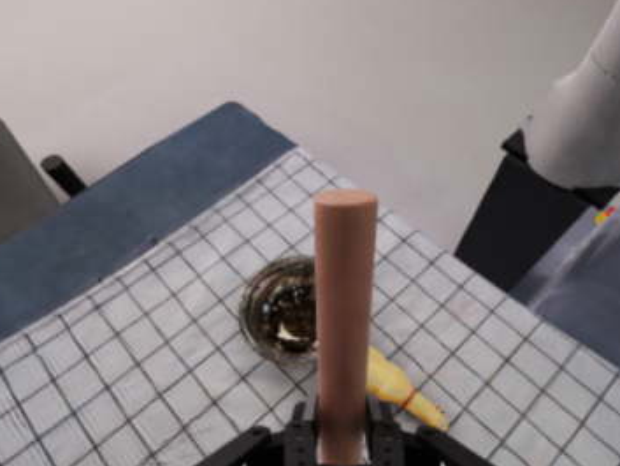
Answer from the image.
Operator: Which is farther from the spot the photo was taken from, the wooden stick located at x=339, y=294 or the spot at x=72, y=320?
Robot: spot at x=72, y=320
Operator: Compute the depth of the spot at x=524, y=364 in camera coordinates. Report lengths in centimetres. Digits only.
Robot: 36.9
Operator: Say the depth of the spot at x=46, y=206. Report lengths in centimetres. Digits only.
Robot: 82.9
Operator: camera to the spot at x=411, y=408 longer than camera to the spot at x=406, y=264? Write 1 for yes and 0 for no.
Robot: 0
